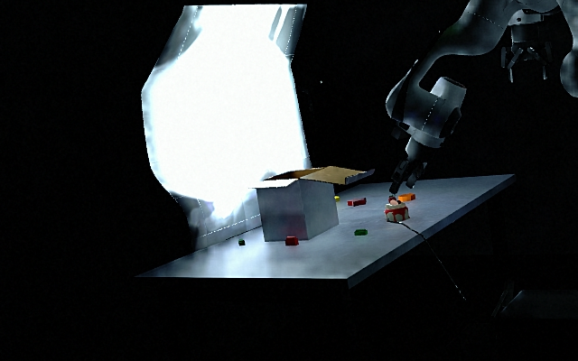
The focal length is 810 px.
The spot at [377, 302] is less than 6 m from camera, true? Return a boolean.
true

Depth of the spot at [289, 200] from the viewer? A rough figure will do.
Somewhere near 2.2 m.

How far back from the lens is the cardboard box seen at [301, 209]? A rough figure will do.
Roughly 2.1 m from the viewpoint.

In terms of depth, which comes first from the camera: the spot at [545, 330] or the strawberry cake seen at [396, 213]?
The spot at [545, 330].

Compare the depth of the spot at [296, 212] and the spot at [307, 273]. Which is farther?
The spot at [296, 212], I'd say.

does the camera sit more than 0.9 m from the spot at [332, 244]
Return a boolean.
true

what depth is the spot at [463, 337] at
A rough figure will do.
Roughly 1.9 m from the viewpoint.

Estimate the real-world distance between the strawberry cake seen at [396, 213] and the spot at [296, 212]. A rough figure will do.
approx 0.3 m

